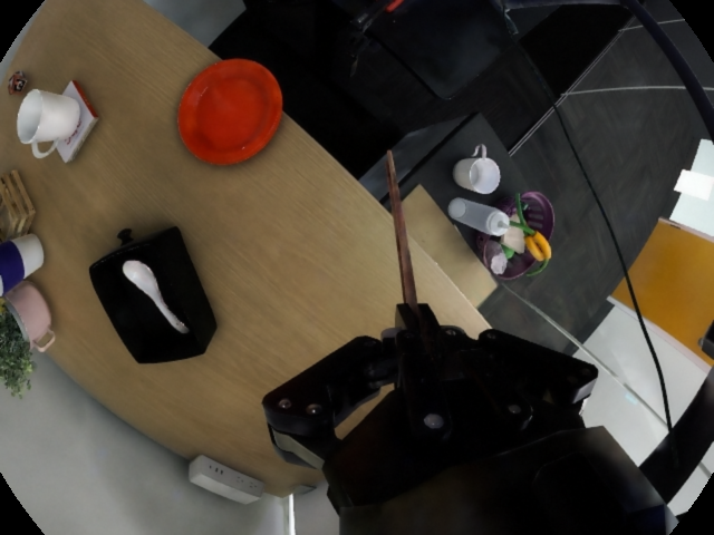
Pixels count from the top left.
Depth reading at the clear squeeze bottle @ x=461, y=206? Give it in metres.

~0.543 m

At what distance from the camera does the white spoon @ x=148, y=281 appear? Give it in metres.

~0.332 m

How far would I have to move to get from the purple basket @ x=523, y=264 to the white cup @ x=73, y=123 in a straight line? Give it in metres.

~0.901 m

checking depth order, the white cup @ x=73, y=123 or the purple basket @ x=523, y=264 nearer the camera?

The white cup

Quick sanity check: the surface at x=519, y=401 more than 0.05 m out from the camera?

Yes

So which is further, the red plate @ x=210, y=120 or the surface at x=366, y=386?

The red plate @ x=210, y=120

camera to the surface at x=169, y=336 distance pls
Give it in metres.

~0.370 m

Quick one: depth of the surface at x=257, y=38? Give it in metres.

~0.828 m

